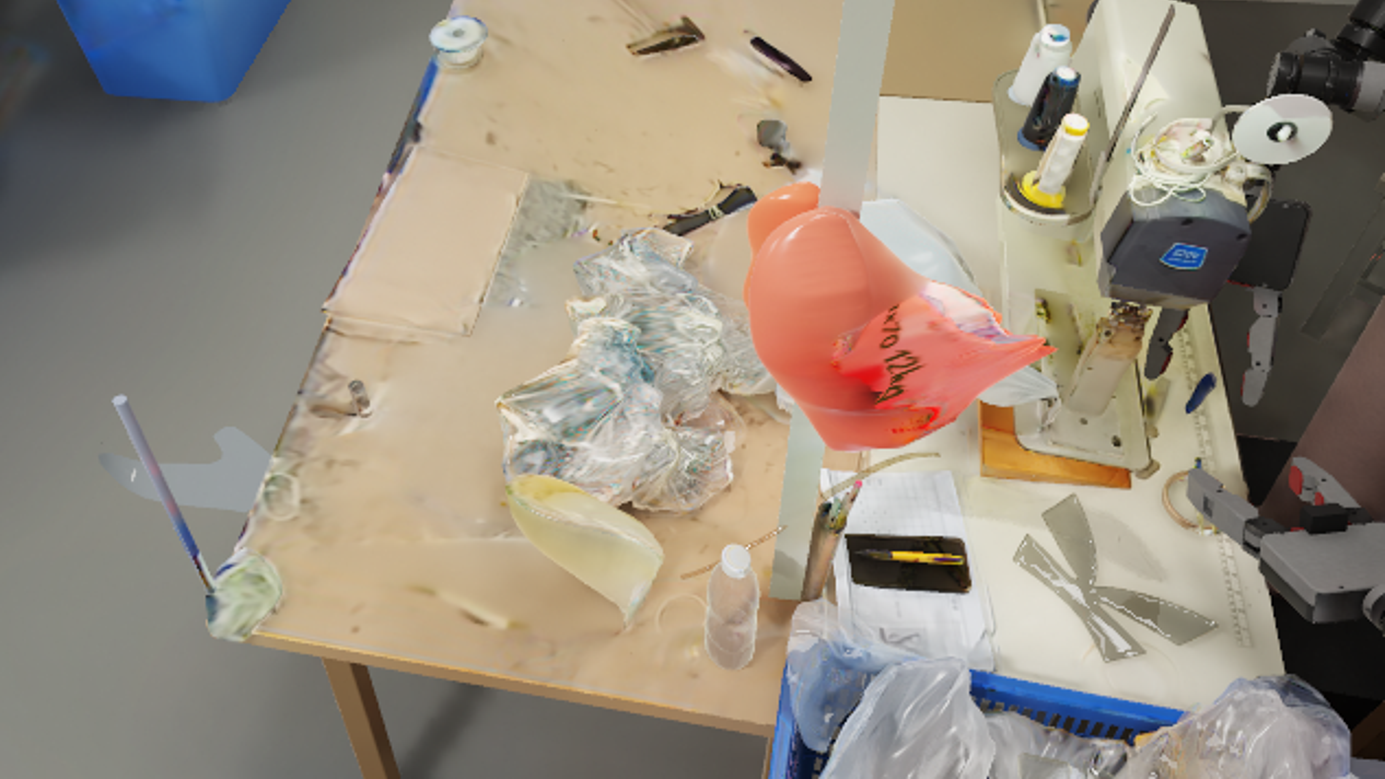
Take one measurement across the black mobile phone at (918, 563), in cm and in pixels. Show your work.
Physical span ~ 14.9 cm
Edge pixels: (849, 561), (969, 566)
Span in pixels = sqrt((969 - 849)**2 + (566 - 561)**2) = 120 px
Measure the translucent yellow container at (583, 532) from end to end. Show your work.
Physical span ~ 20.4 cm
Edge pixels: (523, 474), (649, 591)
Span in pixels = sqrt((649 - 523)**2 + (591 - 474)**2) = 172 px
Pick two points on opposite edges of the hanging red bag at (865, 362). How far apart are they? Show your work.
Physical span ~ 18.3 cm
Edge pixels: (818, 433), (923, 275)
Span in pixels = sqrt((923 - 818)**2 + (433 - 275)**2) = 190 px
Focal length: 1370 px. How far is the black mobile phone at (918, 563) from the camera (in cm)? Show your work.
Distance from the camera = focal length * physical span / span in pixels = 1370 * 14.9 / 120 = 170.1 cm
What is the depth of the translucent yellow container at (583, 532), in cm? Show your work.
Distance from the camera = focal length * physical span / span in pixels = 1370 * 20.4 / 172 = 162.5 cm
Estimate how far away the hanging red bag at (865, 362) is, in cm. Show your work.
Distance from the camera = focal length * physical span / span in pixels = 1370 * 18.3 / 190 = 132.0 cm
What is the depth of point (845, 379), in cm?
123.0
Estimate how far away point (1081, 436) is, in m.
1.829
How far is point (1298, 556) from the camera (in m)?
1.448
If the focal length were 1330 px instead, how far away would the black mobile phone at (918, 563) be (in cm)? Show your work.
Distance from the camera = focal length * physical span / span in pixels = 1330 * 14.9 / 120 = 165.1 cm
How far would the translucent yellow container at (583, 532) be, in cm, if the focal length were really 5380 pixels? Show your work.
Distance from the camera = focal length * physical span / span in pixels = 5380 * 20.4 / 172 = 638.1 cm
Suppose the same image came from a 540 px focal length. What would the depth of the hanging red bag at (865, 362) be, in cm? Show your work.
Distance from the camera = focal length * physical span / span in pixels = 540 * 18.3 / 190 = 52.0 cm
